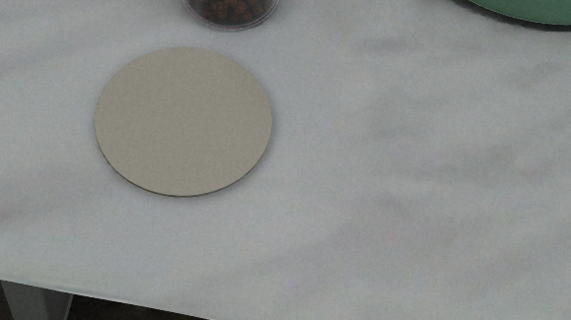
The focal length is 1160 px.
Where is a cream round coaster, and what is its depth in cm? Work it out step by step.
Location: (182, 98)
Endpoints: (94, 122), (272, 122)
Size in the image = 272 - 94 = 178 px
True size ≈ 12.5 cm
Depth = focal length · true size / size in the image = 1160 · 12.5 / 178 = 81.5 cm
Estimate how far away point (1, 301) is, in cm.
152.2
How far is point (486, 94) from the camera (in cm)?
85.0
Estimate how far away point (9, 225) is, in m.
0.78
